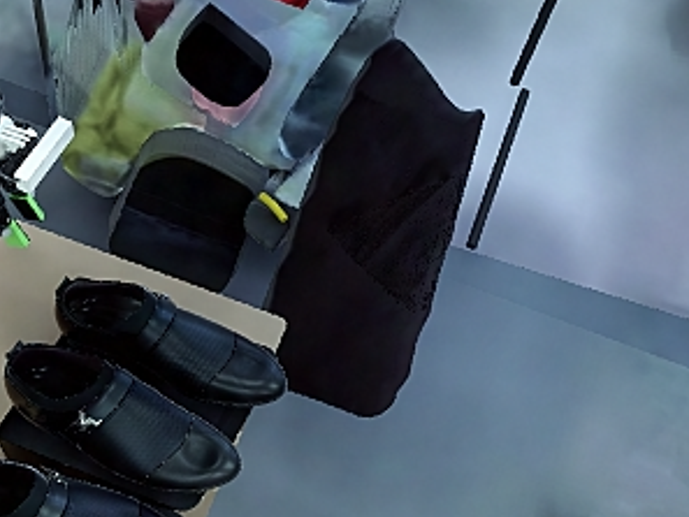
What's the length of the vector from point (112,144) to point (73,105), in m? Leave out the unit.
0.17
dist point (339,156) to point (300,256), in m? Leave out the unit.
0.20
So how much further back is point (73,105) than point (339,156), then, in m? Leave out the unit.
0.44
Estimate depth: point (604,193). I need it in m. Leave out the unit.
2.89
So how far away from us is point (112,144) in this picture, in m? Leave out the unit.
2.53
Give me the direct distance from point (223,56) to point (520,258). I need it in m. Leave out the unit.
0.91
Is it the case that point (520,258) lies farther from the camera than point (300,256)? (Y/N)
Y
